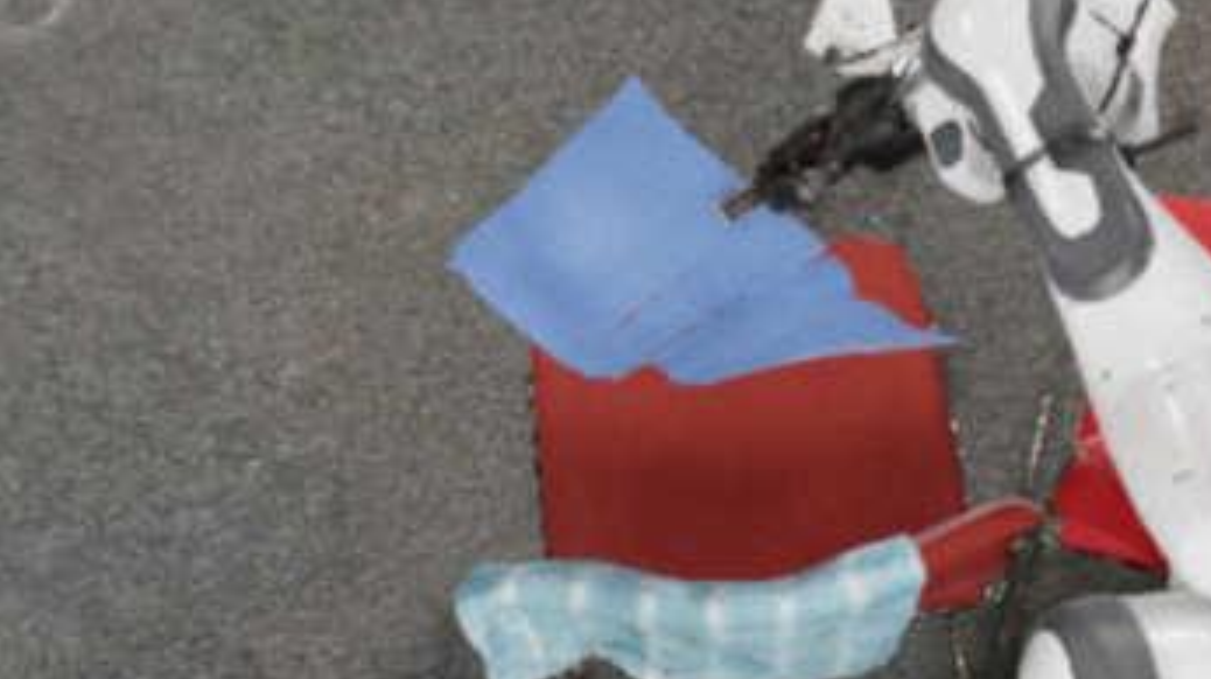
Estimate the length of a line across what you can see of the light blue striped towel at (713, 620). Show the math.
Real span ≈ 37.7 cm
Endpoints: (469, 637), (916, 607)
Apparent span = √((916 − 469)² + (637 − 607)²) = 448 px
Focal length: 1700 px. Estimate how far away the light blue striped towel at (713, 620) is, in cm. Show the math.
Distance from the camera = focal length × real span / apparent span = 1700 × 37.7 / 448 = 143.1 cm
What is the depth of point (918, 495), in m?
1.76
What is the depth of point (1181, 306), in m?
0.91
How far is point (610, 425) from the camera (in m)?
1.81
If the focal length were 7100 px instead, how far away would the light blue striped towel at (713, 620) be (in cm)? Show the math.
Distance from the camera = focal length × real span / apparent span = 7100 × 37.7 / 448 = 597.5 cm
